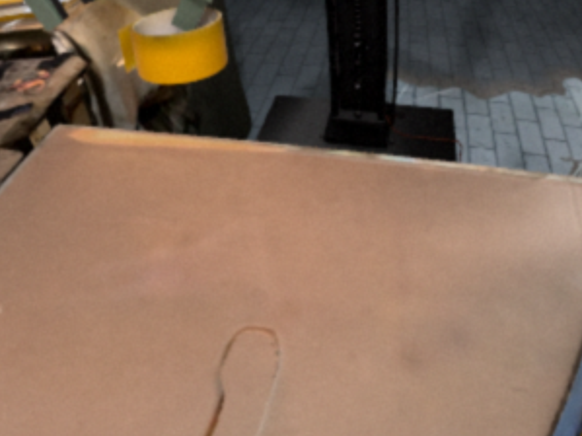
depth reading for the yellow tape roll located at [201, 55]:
357 millimeters
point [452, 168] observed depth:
408 millimeters
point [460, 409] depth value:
265 millimeters
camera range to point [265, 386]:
285 millimeters
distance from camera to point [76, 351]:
300 millimeters
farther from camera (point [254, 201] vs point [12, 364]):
point [254, 201]
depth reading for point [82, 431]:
260 millimeters
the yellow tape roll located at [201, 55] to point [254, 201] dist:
129 millimeters
